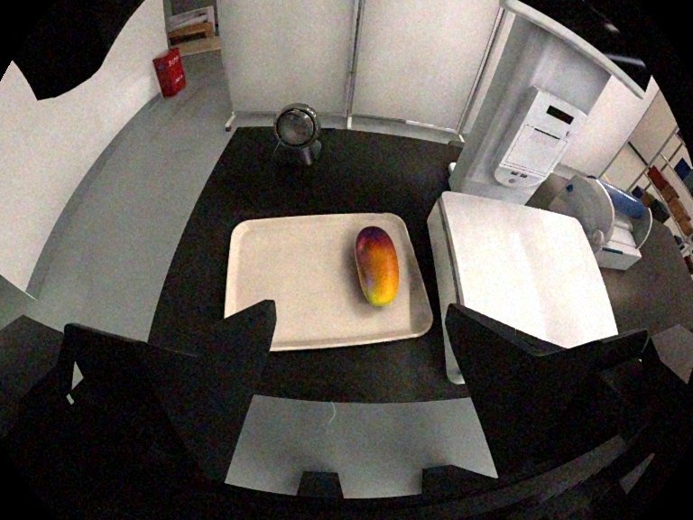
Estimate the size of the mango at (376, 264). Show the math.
Real span ≈ 12.4 cm
Opposite edges: (369, 226), (385, 305)
Apparent span = sqrt((385 - 369)^2 + (305 - 226)^2) = 81 px
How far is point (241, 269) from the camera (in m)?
0.418
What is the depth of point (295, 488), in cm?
80.7
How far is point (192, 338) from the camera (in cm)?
6.4
